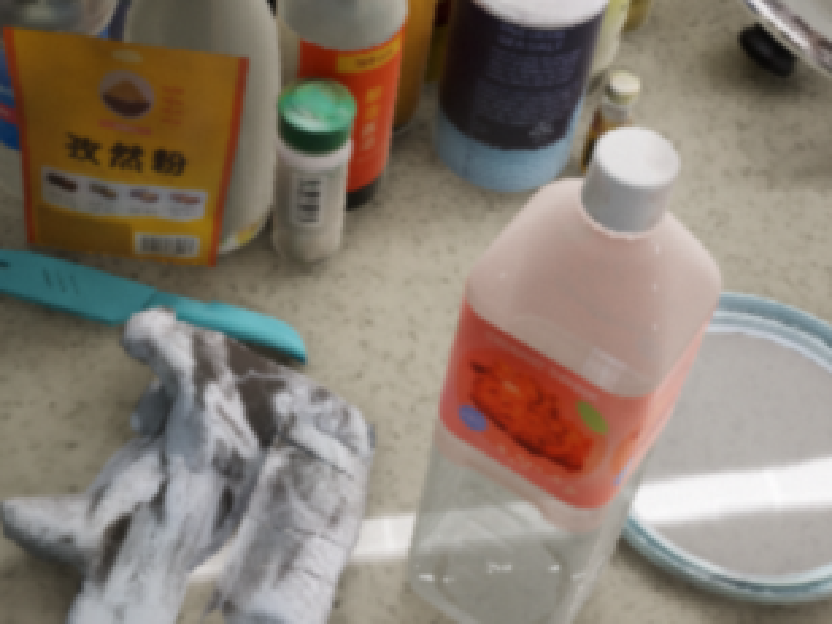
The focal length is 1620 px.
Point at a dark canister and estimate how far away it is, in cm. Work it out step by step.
Position in the image: (522, 104)
Edge pixels: (446, 35), (591, 71)
Span in pixels = sqrt((591 - 446)**2 + (71 - 35)**2) = 149 px
Actual span ~ 8.4 cm
Depth = focal length * actual span / span in pixels = 1620 * 8.4 / 149 = 91.3 cm
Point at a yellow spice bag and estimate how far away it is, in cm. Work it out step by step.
Position in the image: (155, 139)
Edge pixels: (19, 135), (231, 163)
Span in pixels = sqrt((231 - 19)**2 + (163 - 135)**2) = 214 px
Actual span ~ 11.0 cm
Depth = focal length * actual span / span in pixels = 1620 * 11.0 / 214 = 83.3 cm
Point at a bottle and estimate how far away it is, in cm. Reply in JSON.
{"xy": [584, 390], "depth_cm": 60.0}
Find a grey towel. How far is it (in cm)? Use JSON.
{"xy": [276, 463], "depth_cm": 79.5}
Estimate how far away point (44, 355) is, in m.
0.850
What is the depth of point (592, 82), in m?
1.007
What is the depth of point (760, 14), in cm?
94.5
